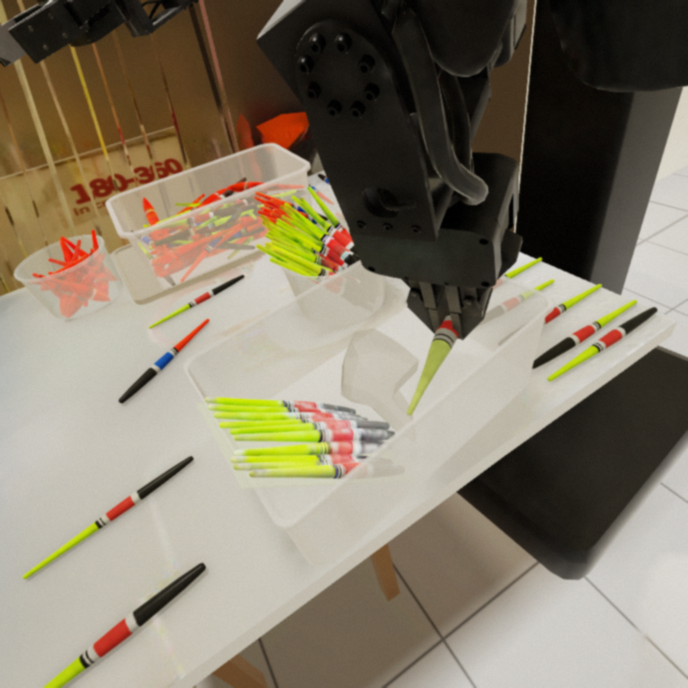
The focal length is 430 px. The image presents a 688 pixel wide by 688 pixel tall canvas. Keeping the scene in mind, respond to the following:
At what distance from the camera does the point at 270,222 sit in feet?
1.41

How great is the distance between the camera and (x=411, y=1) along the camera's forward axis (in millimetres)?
108

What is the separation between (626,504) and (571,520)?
10.5cm

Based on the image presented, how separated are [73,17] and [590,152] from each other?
2.088ft

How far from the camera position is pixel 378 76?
0.418 feet

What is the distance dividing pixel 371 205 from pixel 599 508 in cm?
76.7

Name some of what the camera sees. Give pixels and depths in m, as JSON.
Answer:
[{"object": "yellow stem floats", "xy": [335, 434], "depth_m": 0.271}]

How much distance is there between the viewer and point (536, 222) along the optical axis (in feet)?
2.43

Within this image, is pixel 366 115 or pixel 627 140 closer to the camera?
pixel 366 115

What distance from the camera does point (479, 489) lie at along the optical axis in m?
0.82

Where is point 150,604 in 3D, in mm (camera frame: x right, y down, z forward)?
(-113, 153, 252)

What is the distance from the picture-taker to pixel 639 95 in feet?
1.82

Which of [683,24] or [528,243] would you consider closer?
[683,24]

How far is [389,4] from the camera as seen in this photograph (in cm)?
10.4

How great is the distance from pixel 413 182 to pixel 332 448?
0.17 meters

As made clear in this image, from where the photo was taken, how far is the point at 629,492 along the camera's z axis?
0.74 m

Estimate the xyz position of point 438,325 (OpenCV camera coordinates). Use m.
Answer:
(0.070, -0.014, 0.319)

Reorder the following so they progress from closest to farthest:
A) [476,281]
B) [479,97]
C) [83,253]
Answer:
1. [479,97]
2. [476,281]
3. [83,253]
